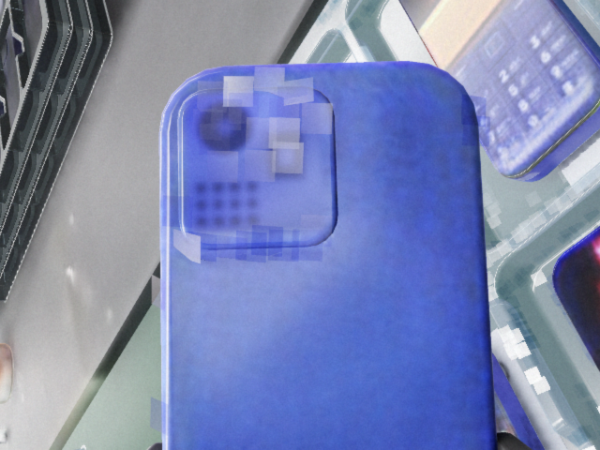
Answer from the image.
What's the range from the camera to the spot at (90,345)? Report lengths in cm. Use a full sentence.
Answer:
The estimated depth of the spot at (90,345) from the camera is 61.0 cm.
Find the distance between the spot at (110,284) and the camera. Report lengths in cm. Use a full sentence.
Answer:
Looking through the camera, the spot at (110,284) is about 57.6 cm away.
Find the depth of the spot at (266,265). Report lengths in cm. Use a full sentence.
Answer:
The distance from the camera to the spot at (266,265) is 10.1 cm.
